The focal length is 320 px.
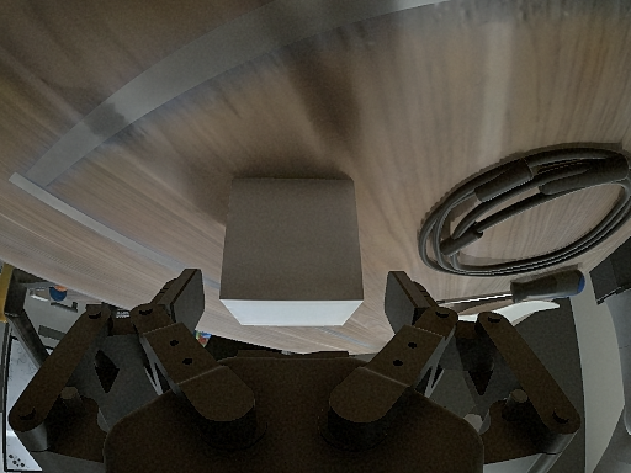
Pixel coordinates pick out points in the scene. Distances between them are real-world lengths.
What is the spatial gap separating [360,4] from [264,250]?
0.109 metres

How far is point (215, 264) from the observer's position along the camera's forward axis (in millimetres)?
279

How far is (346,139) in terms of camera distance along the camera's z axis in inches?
5.52

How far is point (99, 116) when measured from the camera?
114 millimetres

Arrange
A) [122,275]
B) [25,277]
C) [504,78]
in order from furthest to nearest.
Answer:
[25,277], [122,275], [504,78]

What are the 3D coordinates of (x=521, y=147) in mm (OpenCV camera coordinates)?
(106, -46, 139)

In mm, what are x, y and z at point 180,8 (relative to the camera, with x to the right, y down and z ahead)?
(-42, -72, 78)

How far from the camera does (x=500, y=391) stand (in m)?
0.075

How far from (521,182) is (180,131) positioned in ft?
0.563

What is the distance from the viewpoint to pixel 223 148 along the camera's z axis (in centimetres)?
14.2

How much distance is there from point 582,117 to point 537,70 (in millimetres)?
47

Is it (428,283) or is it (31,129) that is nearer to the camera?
(31,129)

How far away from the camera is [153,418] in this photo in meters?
0.056

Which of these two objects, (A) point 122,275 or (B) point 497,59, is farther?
(A) point 122,275

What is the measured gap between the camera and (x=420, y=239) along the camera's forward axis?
8.86 inches

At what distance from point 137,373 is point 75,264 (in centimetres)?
53.8

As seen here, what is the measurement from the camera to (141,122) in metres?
0.122
